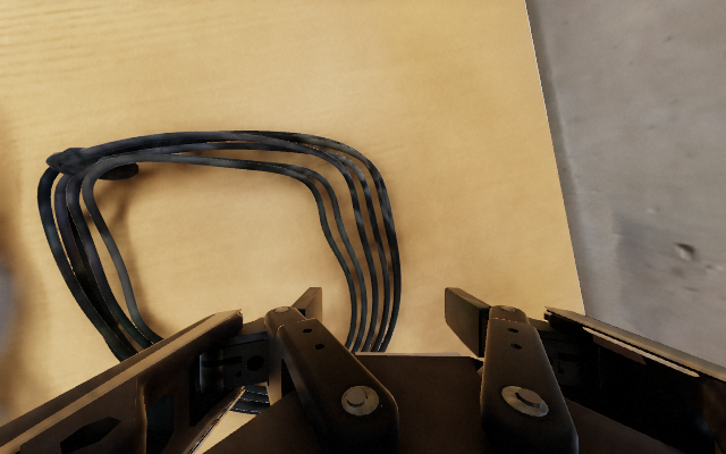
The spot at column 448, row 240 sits 17.8 cm from the camera.
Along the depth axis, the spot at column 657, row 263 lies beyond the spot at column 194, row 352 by 8.4 cm.
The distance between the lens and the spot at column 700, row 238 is 12.3 cm.
